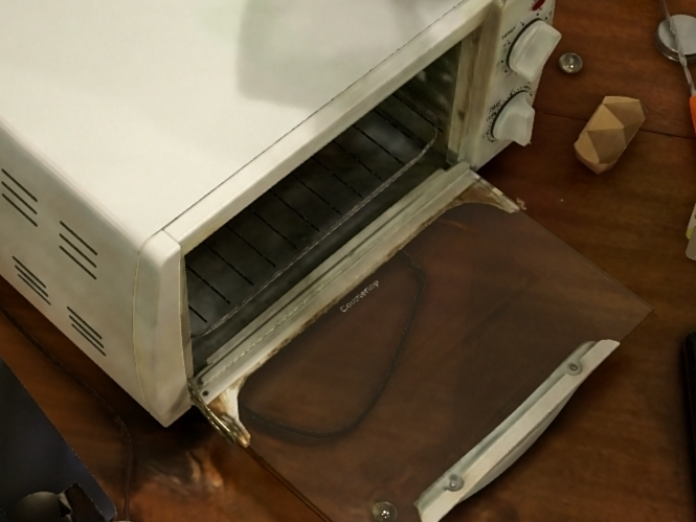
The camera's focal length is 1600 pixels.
[request] Can you tell how far the metal lid located at (695, 41) is from the camera in meters?
[reply] 1.271 m.
[request] Distance from camera to the light wooden block located at (620, 112) minus distance to the white toaster oven located at (218, 165): what is it in meters?
[reply] 0.268 m.
[request] Compute the norm of the vector from the white toaster oven located at (218, 165) to the light wooden block located at (620, 112). [meters]
[reply] 0.392 m.
[request] Check whether the spot at pixel (289, 43) lies at a greater depth than the spot at pixel (588, 70). True or false?
[reply] False.
[request] What's the depth of the spot at pixel (61, 5) in this frame in meters?
[reply] 1.004 m.
